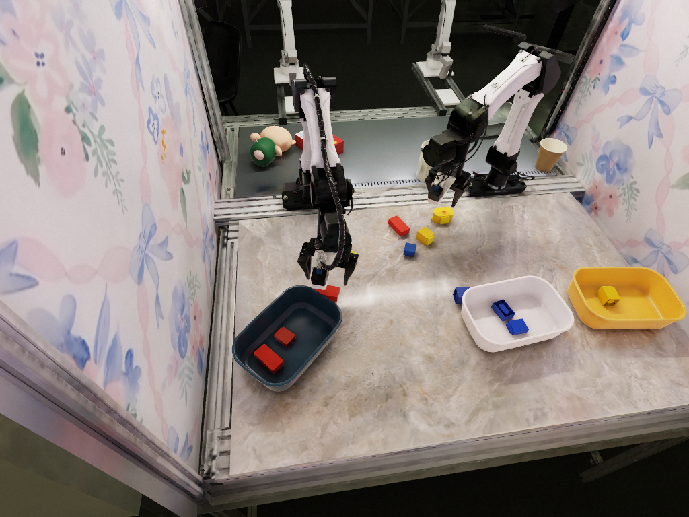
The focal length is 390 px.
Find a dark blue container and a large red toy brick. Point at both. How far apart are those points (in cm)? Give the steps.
Dark blue container: pixel (307, 308), depth ~ 98.6 cm
Large red toy brick: pixel (272, 367), depth ~ 85.6 cm
Offset across the image ~ 12.8 cm
Depth offset = 98.6 - 85.6 = 13.0 cm
Distance = sqrt(offset across the image**2 + depth offset**2) = sqrt(12.8**2 + 13.0**2) = 18.2 cm
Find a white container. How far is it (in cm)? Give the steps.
Pixel: (543, 317)
Edges: (465, 323), (564, 301)
Apparent size = sqrt((564 - 465)**2 + (323 - 301)**2) = 101 px
True size ~ 24.9 cm
Depth = focal length * true size / apparent size = 390 * 24.9 / 101 = 96.1 cm
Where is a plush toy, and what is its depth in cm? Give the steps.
Pixel: (277, 141)
Edges: (250, 156), (286, 130)
Apparent size = sqrt((286 - 250)**2 + (156 - 130)**2) = 44 px
True size ~ 15.5 cm
Depth = focal length * true size / apparent size = 390 * 15.5 / 44 = 137.4 cm
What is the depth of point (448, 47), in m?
1.577
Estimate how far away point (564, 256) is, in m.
1.130
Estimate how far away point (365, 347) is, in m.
0.924
